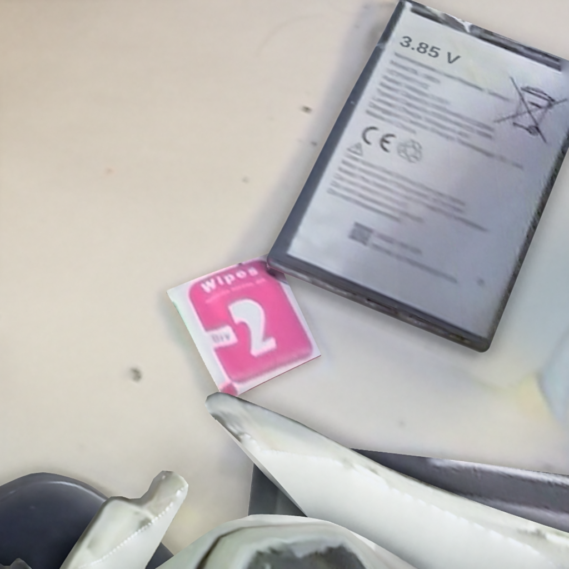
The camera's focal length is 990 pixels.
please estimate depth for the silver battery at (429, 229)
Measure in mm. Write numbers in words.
Two hundred seventy-one millimetres.
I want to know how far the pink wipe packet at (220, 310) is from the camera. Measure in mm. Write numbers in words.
Two hundred sixty-one millimetres.
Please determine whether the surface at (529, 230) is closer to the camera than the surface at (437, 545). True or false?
False.
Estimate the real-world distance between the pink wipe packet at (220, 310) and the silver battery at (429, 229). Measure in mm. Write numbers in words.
Sixty-one millimetres.
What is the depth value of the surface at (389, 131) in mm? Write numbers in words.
Two hundred eighty-three millimetres.
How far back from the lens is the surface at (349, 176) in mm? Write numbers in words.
Two hundred seventy-six millimetres.
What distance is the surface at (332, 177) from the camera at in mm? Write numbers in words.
Two hundred seventy-five millimetres.
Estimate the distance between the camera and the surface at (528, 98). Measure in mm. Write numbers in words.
Two hundred ninety-one millimetres.
